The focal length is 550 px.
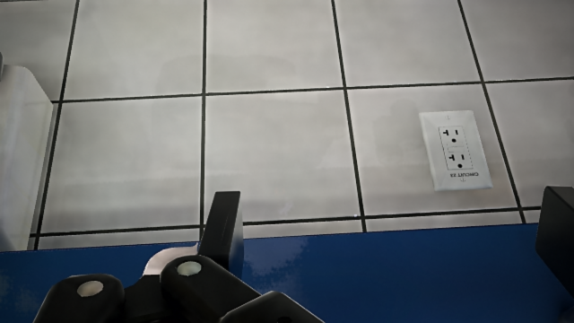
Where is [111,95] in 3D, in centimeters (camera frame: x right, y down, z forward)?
(-25.0, -9.4, 78.6)

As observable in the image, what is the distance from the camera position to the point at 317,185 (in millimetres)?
717

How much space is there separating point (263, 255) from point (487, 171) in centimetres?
51.9

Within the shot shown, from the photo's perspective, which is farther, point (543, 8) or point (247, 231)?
point (543, 8)

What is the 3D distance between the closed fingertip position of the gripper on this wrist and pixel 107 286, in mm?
91

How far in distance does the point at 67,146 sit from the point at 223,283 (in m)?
0.70

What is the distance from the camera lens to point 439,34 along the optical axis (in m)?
0.84

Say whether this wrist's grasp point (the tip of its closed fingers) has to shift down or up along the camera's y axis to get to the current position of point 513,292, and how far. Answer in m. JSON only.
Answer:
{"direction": "down", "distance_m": 0.054}

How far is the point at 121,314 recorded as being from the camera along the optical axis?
0.10 m

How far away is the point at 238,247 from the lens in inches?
5.55

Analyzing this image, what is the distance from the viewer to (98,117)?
0.77m

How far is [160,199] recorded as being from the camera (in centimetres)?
70.7

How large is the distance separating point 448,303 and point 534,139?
0.56 m

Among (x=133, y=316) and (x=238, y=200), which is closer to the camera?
(x=133, y=316)

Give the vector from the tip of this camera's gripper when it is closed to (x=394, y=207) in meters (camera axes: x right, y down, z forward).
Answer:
(0.107, 0.047, 0.533)

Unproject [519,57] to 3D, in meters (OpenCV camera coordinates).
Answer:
(0.348, -0.155, 0.824)

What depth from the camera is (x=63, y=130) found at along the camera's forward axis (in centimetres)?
75.8

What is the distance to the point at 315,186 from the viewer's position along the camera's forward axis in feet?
2.35

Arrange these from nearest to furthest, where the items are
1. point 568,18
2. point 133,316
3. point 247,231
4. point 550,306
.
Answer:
point 133,316, point 550,306, point 247,231, point 568,18

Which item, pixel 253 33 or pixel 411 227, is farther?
pixel 253 33

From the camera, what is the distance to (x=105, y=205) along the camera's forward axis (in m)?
0.70

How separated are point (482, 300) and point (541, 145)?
21.39 inches

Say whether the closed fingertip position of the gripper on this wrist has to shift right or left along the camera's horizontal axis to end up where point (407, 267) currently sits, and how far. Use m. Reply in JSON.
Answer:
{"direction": "right", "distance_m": 0.032}

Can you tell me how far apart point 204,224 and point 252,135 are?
5.63 inches

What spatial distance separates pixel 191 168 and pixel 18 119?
0.711 feet

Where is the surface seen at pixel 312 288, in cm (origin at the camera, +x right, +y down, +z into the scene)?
(1.3, 6.4, 27.7)

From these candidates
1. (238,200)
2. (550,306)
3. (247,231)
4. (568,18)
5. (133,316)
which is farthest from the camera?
(568,18)
